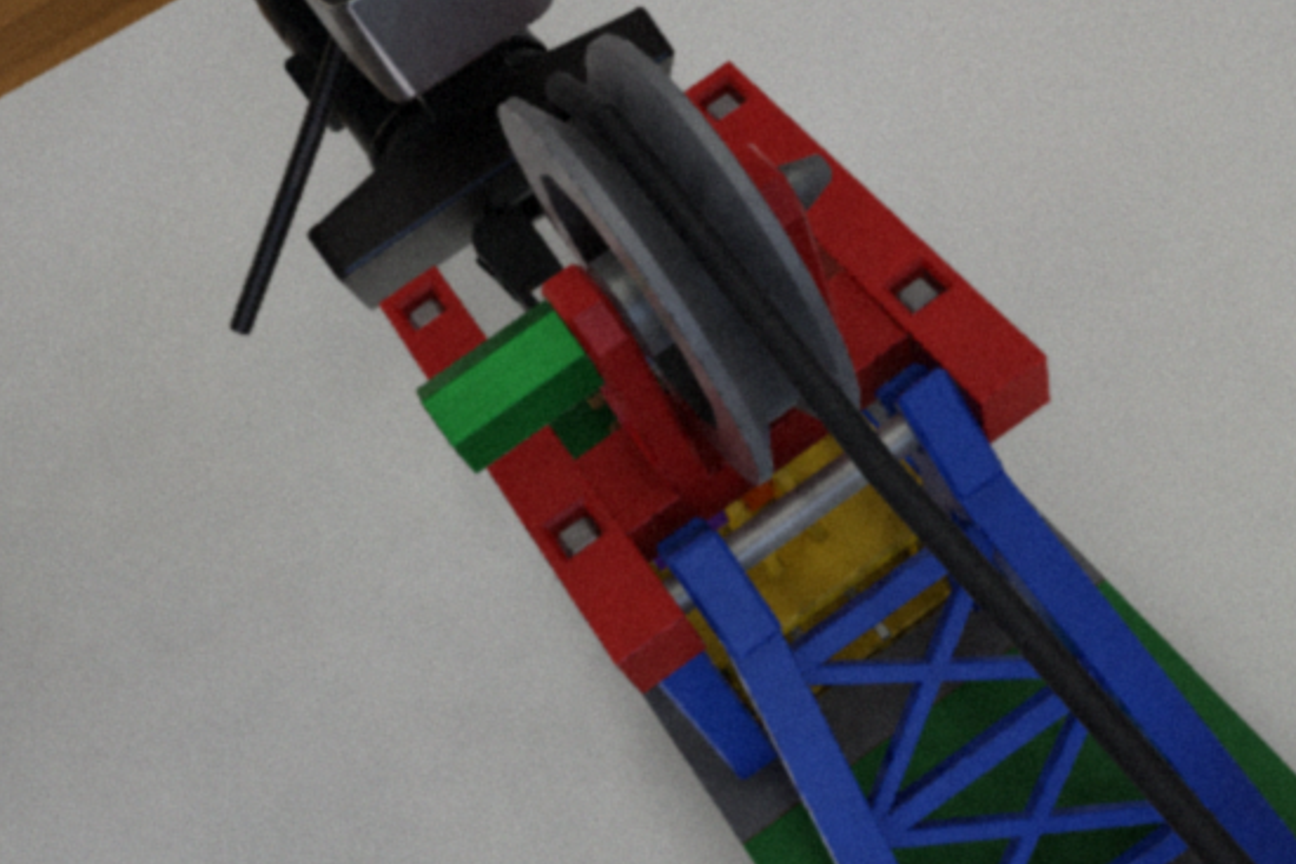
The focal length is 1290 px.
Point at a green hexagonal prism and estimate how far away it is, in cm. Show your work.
Position in the image: (529, 351)
Edge pixels: (443, 433), (576, 340)
Apparent size = sqrt((576 - 443)**2 + (433 - 340)**2) = 162 px
Real size ~ 2.4 cm
Distance from the camera = focal length * real size / apparent size = 1290 * 2.4 / 162 = 19.1 cm
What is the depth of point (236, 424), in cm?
50.7
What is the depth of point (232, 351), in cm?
52.6
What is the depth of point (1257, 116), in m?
0.44
